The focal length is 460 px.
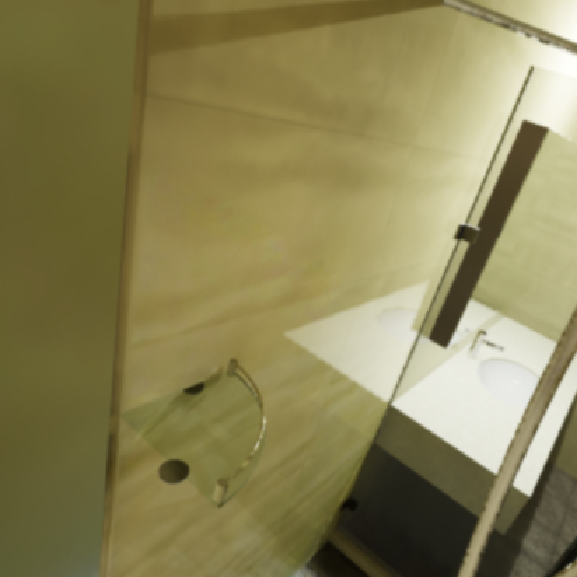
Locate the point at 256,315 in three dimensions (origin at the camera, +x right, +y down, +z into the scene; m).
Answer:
(-0.047, 0.051, 0.791)

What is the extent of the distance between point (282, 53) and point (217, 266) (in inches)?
11.08

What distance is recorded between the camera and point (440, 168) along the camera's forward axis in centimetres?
107.4

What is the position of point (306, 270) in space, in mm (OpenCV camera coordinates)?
(39, -27, 842)

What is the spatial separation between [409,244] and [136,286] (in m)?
0.750

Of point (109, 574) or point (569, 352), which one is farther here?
point (109, 574)

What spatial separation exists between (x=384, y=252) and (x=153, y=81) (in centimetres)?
67.5

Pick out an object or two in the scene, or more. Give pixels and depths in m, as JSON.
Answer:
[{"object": "wall shelf", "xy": [210, 450], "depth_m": 0.625}]

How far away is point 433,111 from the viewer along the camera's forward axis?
927 mm

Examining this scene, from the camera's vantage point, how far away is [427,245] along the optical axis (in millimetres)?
1239

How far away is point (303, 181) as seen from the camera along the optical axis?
28.52 inches

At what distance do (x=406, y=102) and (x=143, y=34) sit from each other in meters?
0.522

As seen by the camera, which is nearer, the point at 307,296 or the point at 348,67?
the point at 348,67

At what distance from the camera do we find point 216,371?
0.777 meters

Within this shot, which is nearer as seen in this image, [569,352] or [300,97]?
[569,352]

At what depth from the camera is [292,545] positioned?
1.571 metres

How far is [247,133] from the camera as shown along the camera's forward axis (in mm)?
604

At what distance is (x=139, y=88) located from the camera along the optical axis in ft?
1.589
